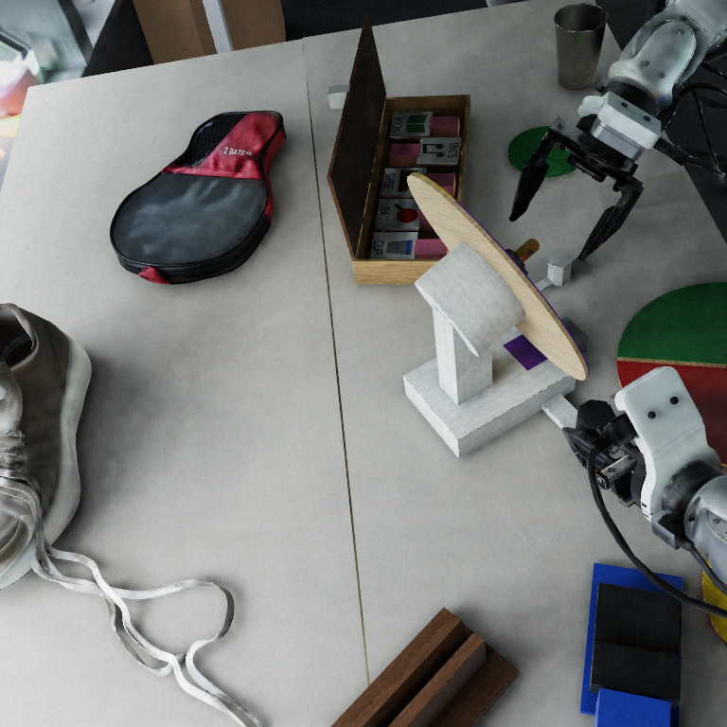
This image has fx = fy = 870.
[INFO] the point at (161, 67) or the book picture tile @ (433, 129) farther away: The point at (161, 67)
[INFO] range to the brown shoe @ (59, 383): 78.2 centimetres
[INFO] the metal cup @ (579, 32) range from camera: 97.7 centimetres
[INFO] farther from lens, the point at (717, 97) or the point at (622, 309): The point at (717, 97)
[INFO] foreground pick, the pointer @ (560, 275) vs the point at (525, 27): The pointer @ (560, 275)
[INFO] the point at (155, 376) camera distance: 84.3 centimetres
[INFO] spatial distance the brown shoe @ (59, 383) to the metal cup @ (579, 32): 67.6 centimetres
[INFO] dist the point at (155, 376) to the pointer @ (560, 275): 40.3 centimetres
